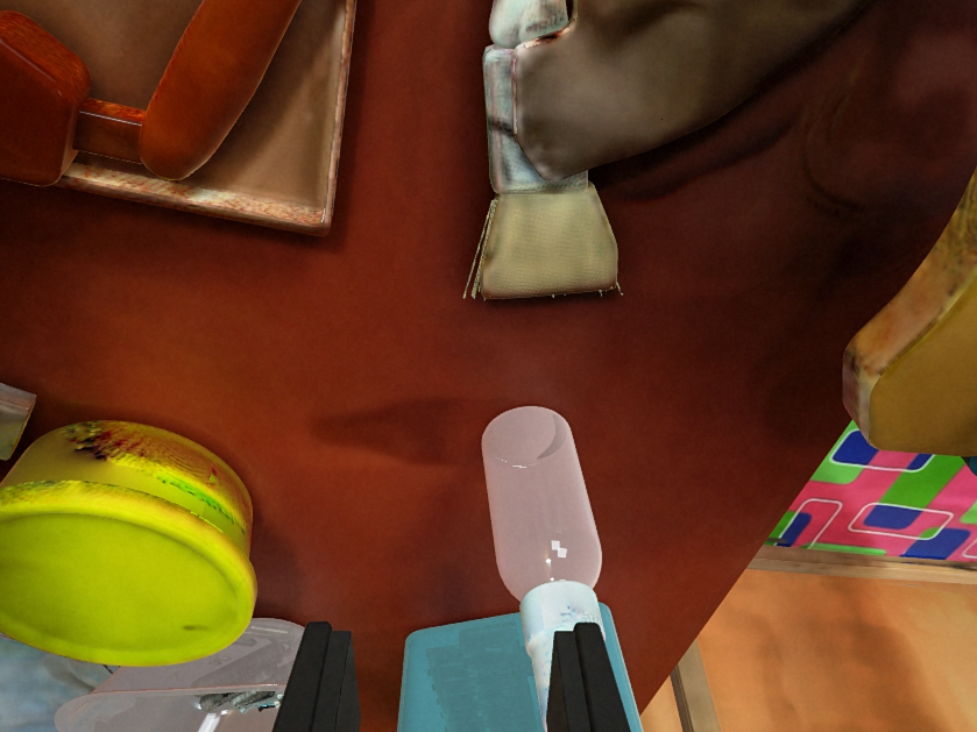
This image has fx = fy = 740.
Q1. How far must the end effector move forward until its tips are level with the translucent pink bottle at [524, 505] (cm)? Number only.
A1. 8.8

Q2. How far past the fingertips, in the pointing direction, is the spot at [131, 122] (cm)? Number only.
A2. 9.6

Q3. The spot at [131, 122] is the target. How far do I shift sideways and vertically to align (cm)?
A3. left by 7.3, then up by 6.9

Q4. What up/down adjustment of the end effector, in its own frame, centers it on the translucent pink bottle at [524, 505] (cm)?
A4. down by 3.6

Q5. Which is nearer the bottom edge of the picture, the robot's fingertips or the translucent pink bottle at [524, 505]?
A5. the robot's fingertips

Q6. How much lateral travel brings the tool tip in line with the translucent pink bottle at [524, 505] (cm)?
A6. right by 2.0

